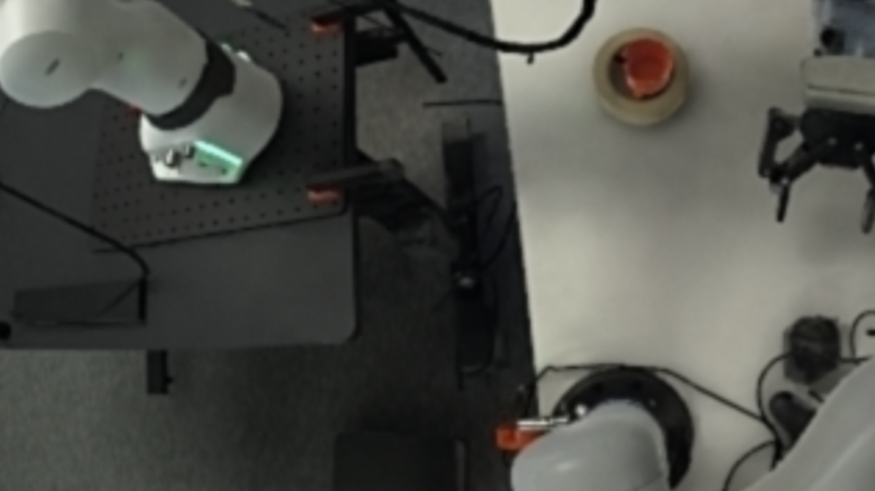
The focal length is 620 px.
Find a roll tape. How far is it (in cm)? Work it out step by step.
Pixel: (654, 109)
Endpoints: (592, 76), (688, 76)
Size in the image = 688 - 592 = 96 px
Real size ~ 11.3 cm
Distance from the camera = focal length * real size / size in the image = 620 * 11.3 / 96 = 73.0 cm
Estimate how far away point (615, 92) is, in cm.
68.9
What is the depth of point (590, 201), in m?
0.693
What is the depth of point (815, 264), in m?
0.598
